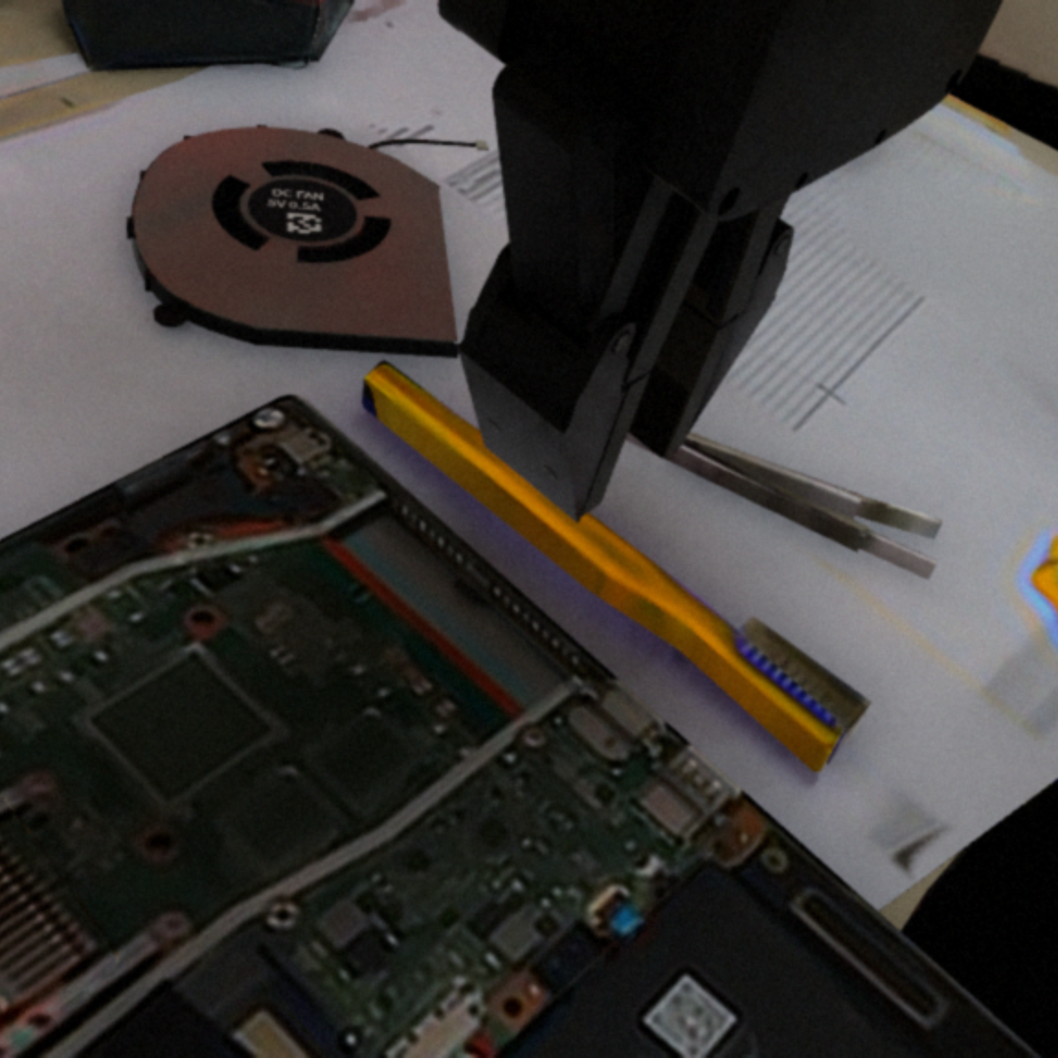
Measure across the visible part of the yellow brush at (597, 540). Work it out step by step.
Actual size ≈ 13.9 cm
Edges: (376, 363), (846, 739)
Size in the image = √((846 - 376)² + (739 - 363)²) = 602 px
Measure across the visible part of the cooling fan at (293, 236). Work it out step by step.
Actual size ≈ 8.0 cm
Edges: (127, 224), (446, 248)
Size in the image = √((446 - 127)² + (248 - 224)²) = 320 px
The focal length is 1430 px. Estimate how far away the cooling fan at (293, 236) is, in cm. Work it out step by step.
Depth = focal length · actual size / size in the image = 1430 · 8.0 / 320 = 35.8 cm
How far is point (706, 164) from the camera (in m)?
0.195
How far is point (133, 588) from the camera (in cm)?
26.5
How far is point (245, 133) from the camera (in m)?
0.397
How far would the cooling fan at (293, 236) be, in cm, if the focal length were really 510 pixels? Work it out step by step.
Depth = focal length · actual size / size in the image = 510 · 8.0 / 320 = 12.8 cm
